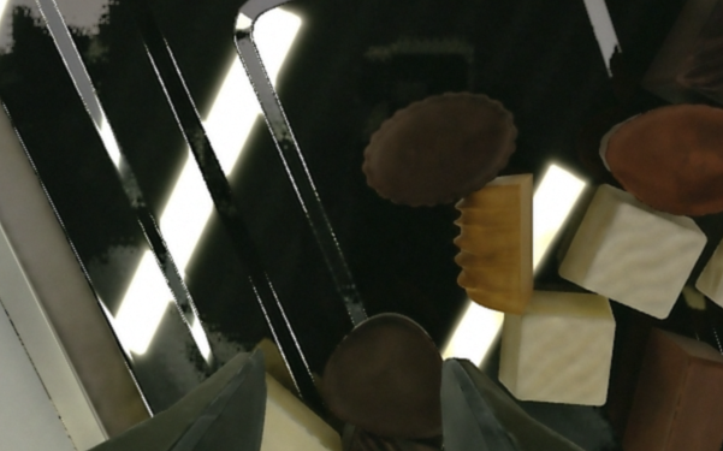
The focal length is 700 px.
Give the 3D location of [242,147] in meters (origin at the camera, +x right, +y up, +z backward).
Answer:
(-0.032, 0.021, -0.187)

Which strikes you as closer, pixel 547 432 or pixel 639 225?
pixel 547 432

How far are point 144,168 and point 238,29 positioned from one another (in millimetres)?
45

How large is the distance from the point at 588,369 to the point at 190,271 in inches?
4.26

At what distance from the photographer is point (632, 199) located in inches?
6.83

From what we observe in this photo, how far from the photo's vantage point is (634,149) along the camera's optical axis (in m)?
0.164

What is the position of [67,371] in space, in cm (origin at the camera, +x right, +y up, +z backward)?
(-8.0, -4.0, -19.0)

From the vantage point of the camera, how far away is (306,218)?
0.189 m

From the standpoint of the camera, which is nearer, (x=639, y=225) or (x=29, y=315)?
(x=639, y=225)

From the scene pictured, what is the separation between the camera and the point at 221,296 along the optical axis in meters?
0.194

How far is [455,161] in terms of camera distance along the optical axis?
16.5cm

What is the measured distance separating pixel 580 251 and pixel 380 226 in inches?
2.03

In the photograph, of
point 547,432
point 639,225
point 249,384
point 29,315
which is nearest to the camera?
point 547,432

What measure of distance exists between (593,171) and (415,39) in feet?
0.187

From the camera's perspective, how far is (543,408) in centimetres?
19.3

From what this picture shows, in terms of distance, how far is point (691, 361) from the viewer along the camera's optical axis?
0.543 feet

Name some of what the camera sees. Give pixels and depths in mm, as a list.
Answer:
- white square chocolate (544, 367): 174 mm
- dark oval chocolate (468, 138): 164 mm
- golden chocolate (501, 284): 166 mm

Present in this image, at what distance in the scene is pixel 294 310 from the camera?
7.65 inches
